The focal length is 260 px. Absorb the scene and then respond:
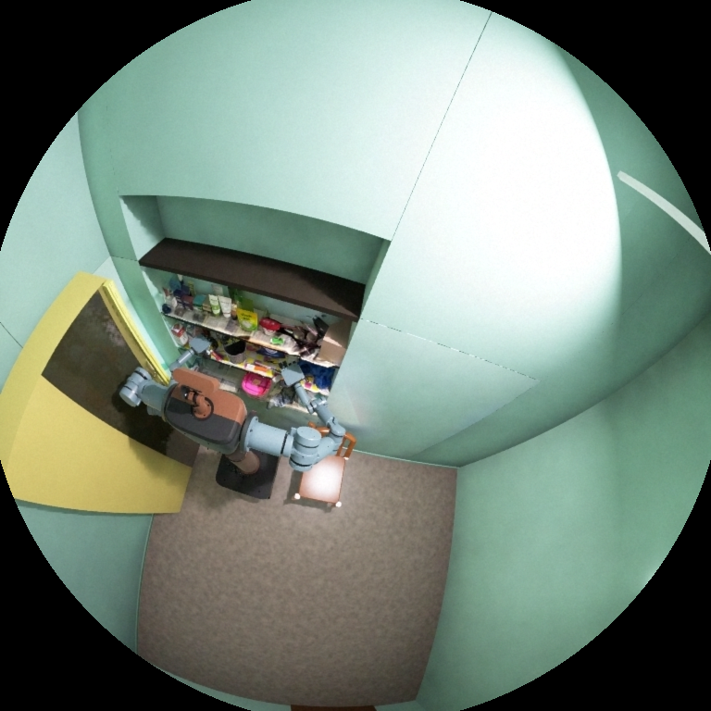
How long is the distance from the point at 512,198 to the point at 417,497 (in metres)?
2.583

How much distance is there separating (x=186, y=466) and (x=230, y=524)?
641 mm

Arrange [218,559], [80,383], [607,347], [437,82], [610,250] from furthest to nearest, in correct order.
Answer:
[218,559], [607,347], [80,383], [610,250], [437,82]

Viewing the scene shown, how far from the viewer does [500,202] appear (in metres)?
0.501

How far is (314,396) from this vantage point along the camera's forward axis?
5.368ft

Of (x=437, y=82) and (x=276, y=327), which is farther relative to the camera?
(x=276, y=327)

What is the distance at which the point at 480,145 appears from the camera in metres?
0.400

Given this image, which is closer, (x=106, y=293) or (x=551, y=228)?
(x=551, y=228)

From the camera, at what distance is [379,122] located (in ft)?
1.335

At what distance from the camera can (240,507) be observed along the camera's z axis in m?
1.817

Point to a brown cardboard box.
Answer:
(333, 348)

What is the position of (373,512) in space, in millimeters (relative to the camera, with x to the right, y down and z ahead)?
(171, 1486, 2101)

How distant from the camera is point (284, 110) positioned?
39.1 cm

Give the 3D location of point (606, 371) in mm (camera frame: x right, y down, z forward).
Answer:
(1346, 87, 892)

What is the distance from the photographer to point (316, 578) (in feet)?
5.345

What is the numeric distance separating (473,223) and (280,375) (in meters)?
1.246

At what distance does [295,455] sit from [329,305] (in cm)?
56.2

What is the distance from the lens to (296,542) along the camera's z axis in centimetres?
178.6
